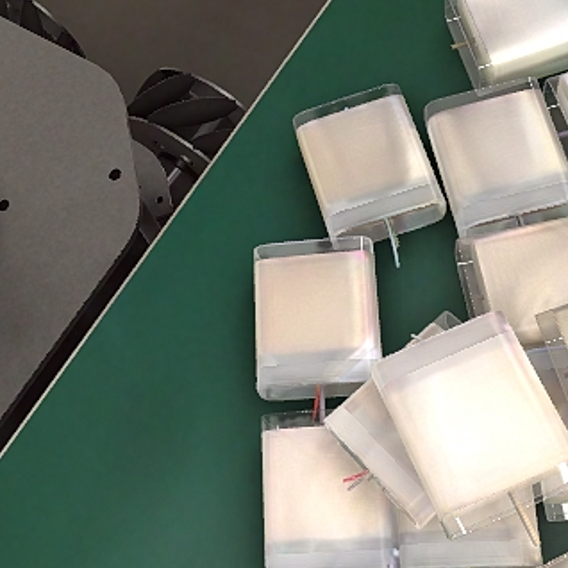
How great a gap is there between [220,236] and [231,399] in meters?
0.062

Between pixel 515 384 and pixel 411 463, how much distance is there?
0.038 metres

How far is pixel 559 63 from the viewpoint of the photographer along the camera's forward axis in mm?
344

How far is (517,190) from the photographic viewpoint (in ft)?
1.048

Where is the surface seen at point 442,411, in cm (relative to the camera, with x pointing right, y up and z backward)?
(4.3, -3.5, -26.0)

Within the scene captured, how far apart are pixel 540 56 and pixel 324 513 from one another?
0.178m

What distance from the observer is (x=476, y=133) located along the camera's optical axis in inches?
12.97

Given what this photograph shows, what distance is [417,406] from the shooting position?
0.858ft

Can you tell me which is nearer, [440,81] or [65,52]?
[440,81]

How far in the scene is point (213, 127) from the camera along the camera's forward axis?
109.1cm

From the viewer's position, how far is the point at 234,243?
34.8cm

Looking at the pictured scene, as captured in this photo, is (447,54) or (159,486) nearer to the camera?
(159,486)

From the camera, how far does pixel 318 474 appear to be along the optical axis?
0.965 feet

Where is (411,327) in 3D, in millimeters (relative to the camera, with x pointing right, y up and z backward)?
(44, -15, -326)

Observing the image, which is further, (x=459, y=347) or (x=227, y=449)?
(x=227, y=449)

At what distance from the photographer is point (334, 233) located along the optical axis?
0.325 meters

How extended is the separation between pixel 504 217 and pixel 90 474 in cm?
16.5
